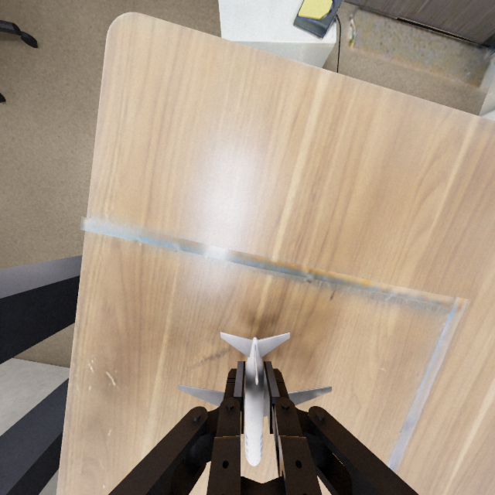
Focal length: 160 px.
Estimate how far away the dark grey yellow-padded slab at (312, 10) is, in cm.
64.0
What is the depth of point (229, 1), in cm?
62.3
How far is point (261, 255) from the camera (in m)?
0.184
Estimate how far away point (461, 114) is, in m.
0.169
